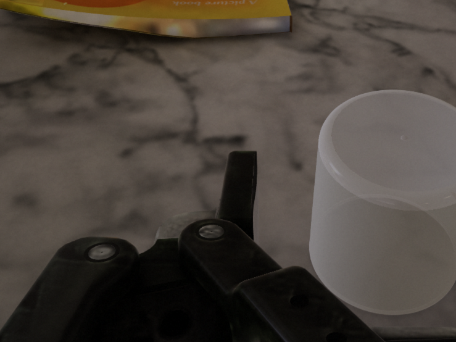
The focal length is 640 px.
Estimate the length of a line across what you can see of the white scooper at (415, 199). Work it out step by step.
Physical span ≈ 6.2 cm
Edge pixels: (406, 314), (425, 94)
Apparent span = √((425 - 406)² + (314 - 94)²) = 221 px
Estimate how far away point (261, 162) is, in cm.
23.0
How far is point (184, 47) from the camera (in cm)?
28.1
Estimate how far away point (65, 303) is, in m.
0.096
